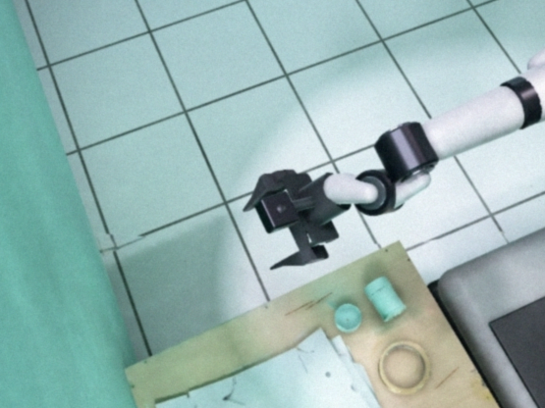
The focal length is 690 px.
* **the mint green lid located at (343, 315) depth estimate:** 1.27 m
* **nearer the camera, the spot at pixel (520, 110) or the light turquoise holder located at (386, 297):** the spot at pixel (520, 110)
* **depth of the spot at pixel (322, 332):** 1.24 m
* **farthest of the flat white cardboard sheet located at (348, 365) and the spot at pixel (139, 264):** the spot at pixel (139, 264)
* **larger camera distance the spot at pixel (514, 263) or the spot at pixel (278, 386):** the spot at pixel (514, 263)
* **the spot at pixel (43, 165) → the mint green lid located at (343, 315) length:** 0.61 m
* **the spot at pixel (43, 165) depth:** 1.26 m
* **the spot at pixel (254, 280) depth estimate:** 1.61 m
